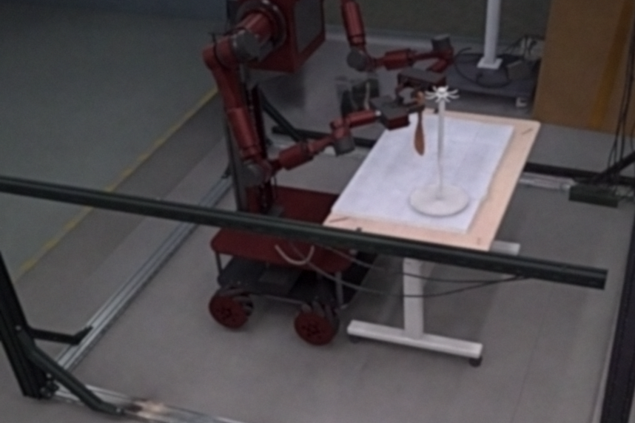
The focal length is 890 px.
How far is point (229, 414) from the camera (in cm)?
333.6
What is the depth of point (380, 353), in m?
3.57
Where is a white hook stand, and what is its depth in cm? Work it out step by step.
Position in the image: (457, 201)
Opposite edges: (439, 88), (439, 217)
Span in the image = 217 - 88 = 129 px
Actual span ≈ 44.7 cm
Depth = focal length × actual span / span in the image = 890 × 44.7 / 129 = 308.4 cm
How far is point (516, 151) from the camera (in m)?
3.50
